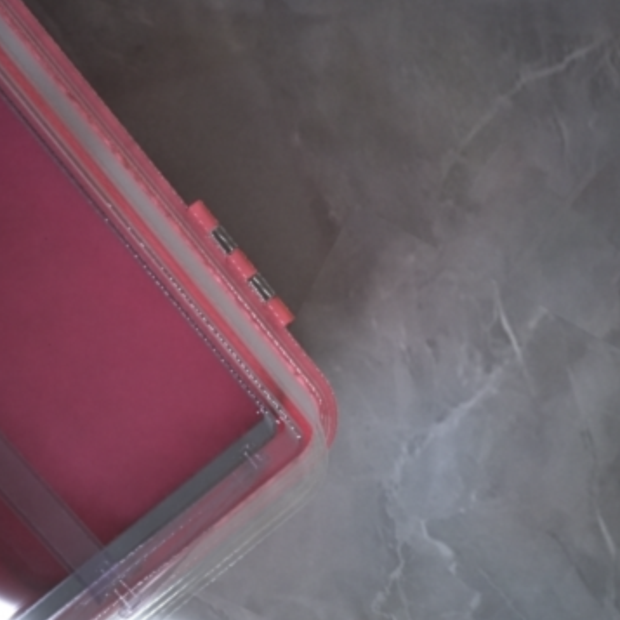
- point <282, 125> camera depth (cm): 26.1
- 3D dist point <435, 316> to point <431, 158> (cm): 6.5
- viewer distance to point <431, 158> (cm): 26.9
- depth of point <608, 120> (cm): 27.7
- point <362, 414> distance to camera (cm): 26.8
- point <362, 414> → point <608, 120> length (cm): 16.0
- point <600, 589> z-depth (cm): 28.2
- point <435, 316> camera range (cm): 27.0
